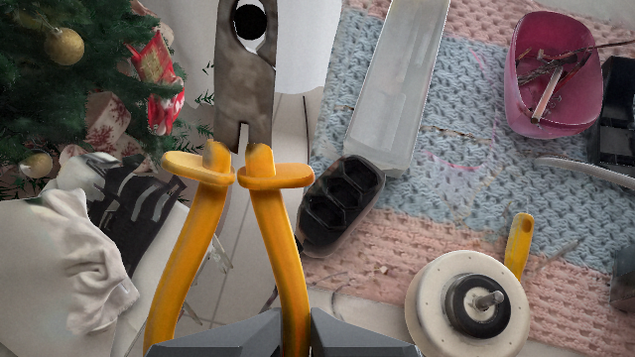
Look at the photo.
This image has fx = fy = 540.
Let me know the depth of the black power strip at pixel (353, 175). Give it in inches. Digits only.
18.1
closer one? the translucent plastic box at pixel (379, 139) / the white fan motor at pixel (486, 319)
white fan motor
I want to know how far the black white cloth at pixel (130, 247) is from the yellow screwdriver at pixel (514, 258). Give it in inches. Digits only.
13.6
Taking 40 inches as the threshold, is pixel (521, 137) beyond it from the camera? True or false?
false
Give me the range from the camera to the black white cloth at pixel (130, 247). Give it in inches. Digits only.
20.0
Which of the two, the white cable at pixel (618, 179) or pixel (186, 232), is further from the camera?
white cable at pixel (618, 179)
Estimate depth: the yellow screwdriver at pixel (514, 258). Give it in inches. Digits only.
17.8
The yellow pliers at pixel (245, 92) is how far from the camera? Give it in inches. Digits only.
6.0
